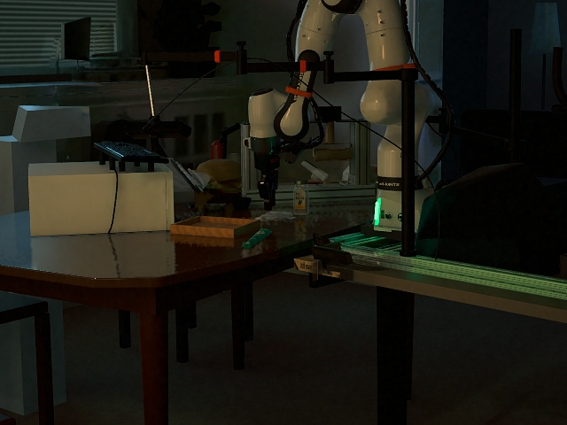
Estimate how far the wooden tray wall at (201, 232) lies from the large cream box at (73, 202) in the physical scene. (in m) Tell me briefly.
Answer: Best guess: 0.37 m.
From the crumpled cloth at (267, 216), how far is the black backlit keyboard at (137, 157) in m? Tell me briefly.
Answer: Close to 0.52 m.
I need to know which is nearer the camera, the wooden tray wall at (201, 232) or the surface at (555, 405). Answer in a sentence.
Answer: I'd say the wooden tray wall at (201, 232).
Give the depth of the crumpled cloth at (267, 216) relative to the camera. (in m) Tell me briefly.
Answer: Roughly 3.23 m from the viewpoint.
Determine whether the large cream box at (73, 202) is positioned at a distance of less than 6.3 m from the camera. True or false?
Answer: true
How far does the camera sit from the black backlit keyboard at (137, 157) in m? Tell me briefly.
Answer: Roughly 2.88 m.
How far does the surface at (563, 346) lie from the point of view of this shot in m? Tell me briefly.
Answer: Close to 4.57 m.
